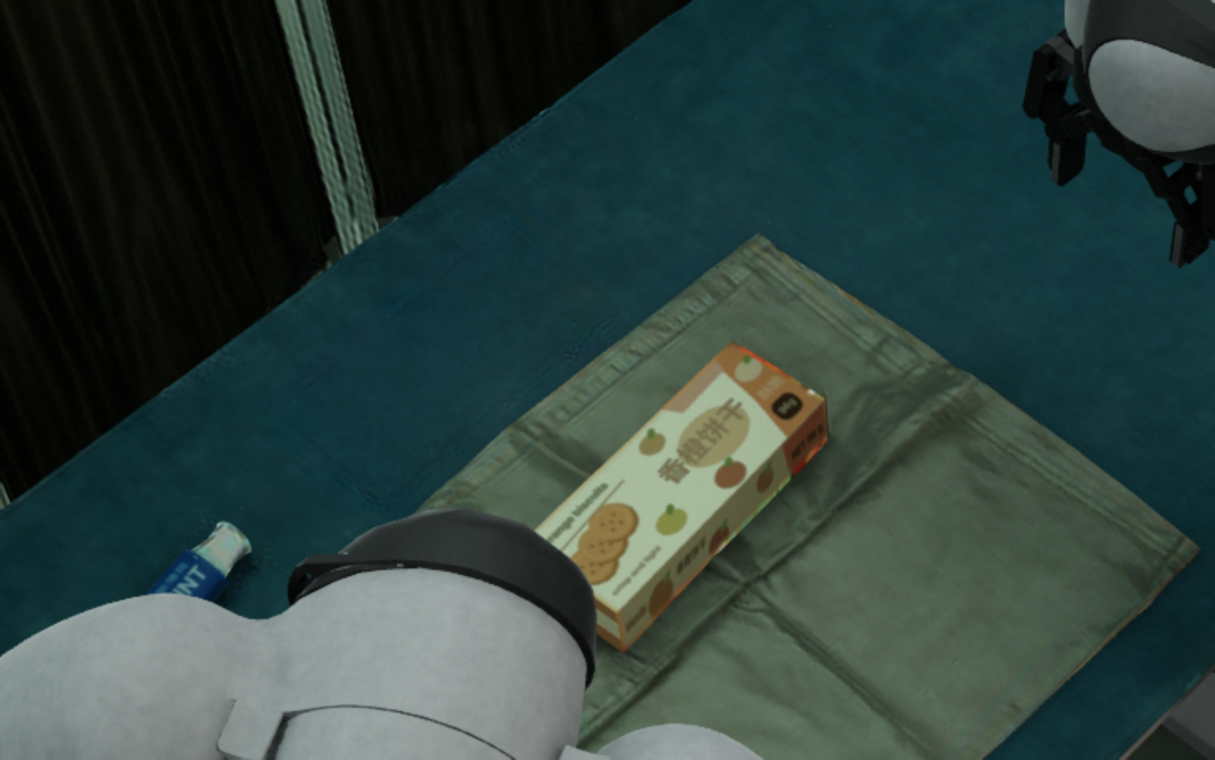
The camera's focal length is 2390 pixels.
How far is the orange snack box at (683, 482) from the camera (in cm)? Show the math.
True span ≈ 9.9 cm
Edges: (634, 433), (735, 534)
Span in the image = √((735 − 634)² + (534 − 433)²) = 143 px
Distance = focal length × true span ÷ span in the image = 2390 × 9.9 ÷ 143 = 165.5 cm
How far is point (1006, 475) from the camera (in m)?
1.68
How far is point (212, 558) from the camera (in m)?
1.66
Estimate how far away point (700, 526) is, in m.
1.61
